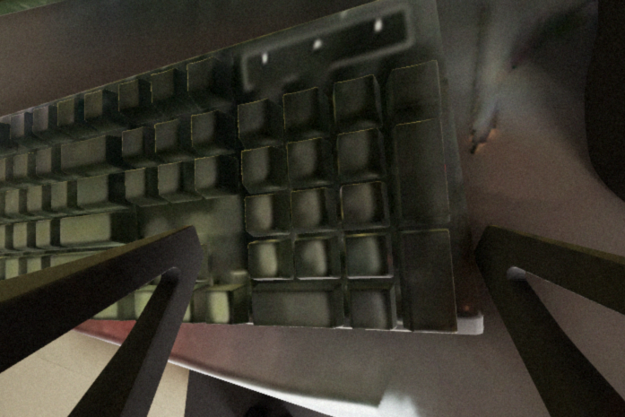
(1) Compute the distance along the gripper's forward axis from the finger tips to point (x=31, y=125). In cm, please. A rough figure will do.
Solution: Around 8cm.
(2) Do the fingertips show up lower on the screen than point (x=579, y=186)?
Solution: Yes.
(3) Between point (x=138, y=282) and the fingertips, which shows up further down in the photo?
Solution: Point (x=138, y=282).
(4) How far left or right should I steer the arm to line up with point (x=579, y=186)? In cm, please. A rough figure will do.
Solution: 9cm right.
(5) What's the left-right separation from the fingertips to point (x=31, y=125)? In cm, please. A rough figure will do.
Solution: 17cm left.
